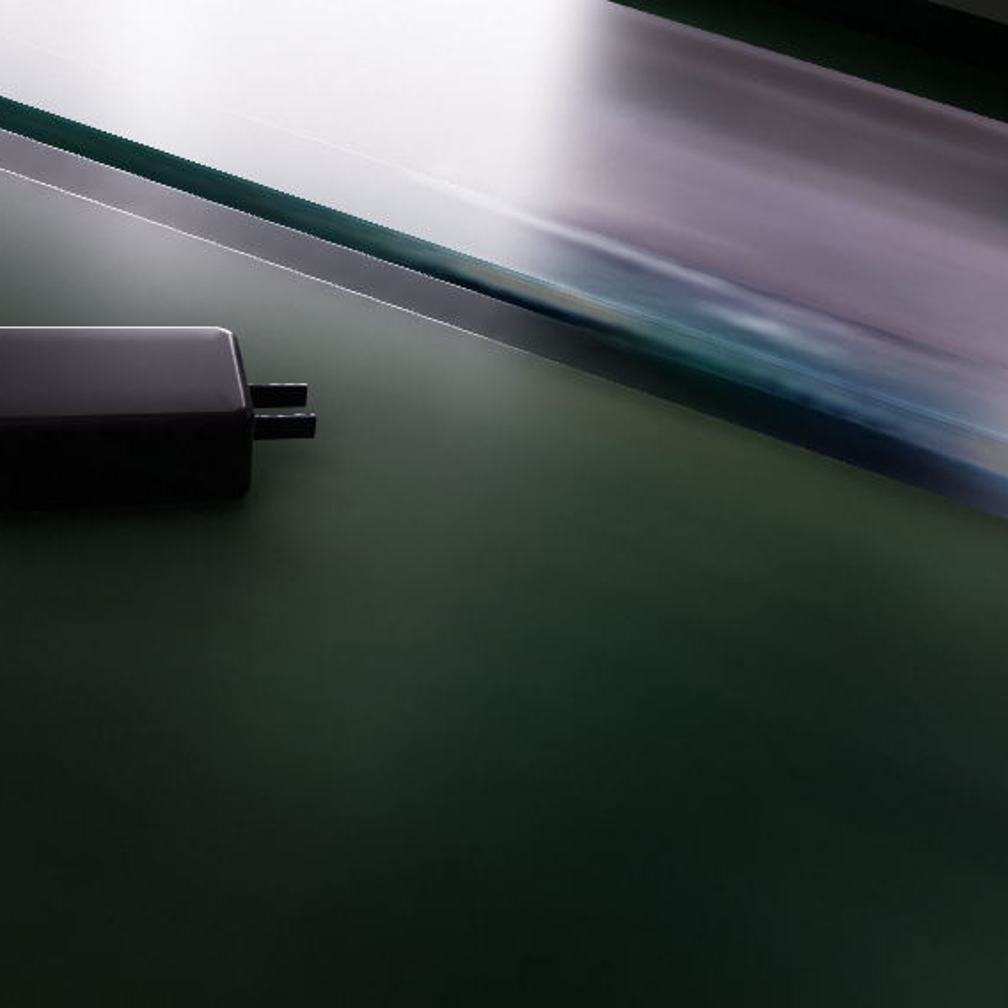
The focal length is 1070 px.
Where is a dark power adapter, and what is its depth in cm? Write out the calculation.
Location: (181, 396)
Edge pixels: (137, 326), (137, 505)
Span in pixels = 505 - 326 = 179 px
Actual span ≈ 4.4 cm
Distance = focal length · actual span / span in pixels = 1070 · 4.4 / 179 = 26.3 cm
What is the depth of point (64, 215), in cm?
33.9
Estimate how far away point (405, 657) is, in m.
0.230
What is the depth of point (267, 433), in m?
0.258
